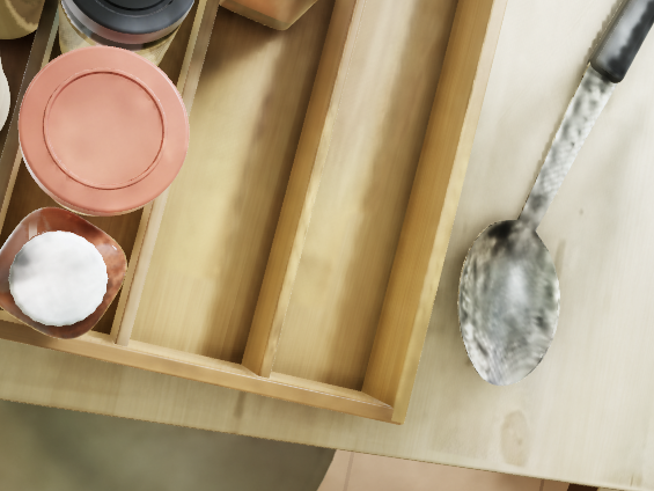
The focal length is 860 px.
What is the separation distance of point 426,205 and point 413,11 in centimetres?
10.4

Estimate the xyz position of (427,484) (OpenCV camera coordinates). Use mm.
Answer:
(171, 406, 1459)

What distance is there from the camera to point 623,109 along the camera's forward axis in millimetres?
492

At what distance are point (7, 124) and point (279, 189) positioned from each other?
0.128 meters

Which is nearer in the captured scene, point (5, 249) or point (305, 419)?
point (5, 249)

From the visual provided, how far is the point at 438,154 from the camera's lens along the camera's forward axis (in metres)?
0.424

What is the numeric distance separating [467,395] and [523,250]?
8.4 centimetres

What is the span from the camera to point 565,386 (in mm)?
482

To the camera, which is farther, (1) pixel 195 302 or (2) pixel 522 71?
(2) pixel 522 71

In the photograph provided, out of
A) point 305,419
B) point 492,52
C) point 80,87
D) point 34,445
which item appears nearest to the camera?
point 80,87

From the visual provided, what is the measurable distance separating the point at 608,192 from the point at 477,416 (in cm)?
14.7

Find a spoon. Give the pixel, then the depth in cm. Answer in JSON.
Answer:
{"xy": [507, 256], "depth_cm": 46.7}

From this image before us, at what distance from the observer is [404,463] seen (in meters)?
1.446

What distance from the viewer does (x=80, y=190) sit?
0.927 feet

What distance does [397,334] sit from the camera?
41.3 cm

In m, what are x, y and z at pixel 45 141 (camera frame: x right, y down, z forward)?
(-0.090, -0.033, 0.278)

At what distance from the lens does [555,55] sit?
47.9 cm

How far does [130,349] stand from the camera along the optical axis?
361 mm
